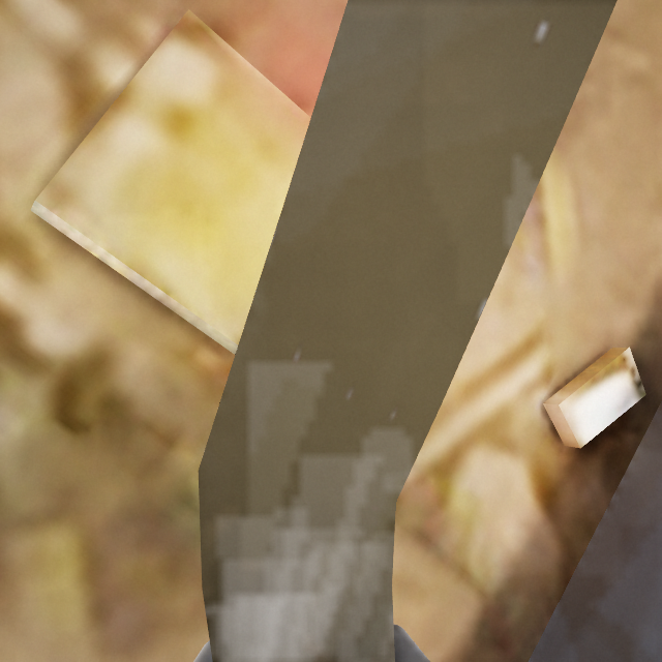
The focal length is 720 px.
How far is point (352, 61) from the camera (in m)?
0.061
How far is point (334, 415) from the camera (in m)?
0.073
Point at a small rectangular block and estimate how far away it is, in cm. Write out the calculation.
Location: (579, 422)
Opposite edges: (579, 374), (615, 419)
Apparent size = √((615 − 579)² + (419 − 374)²) = 58 px
Real size ≈ 2.1 cm
Depth = focal length × real size / apparent size = 720 × 2.1 / 58 = 26.1 cm
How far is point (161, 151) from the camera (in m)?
0.181
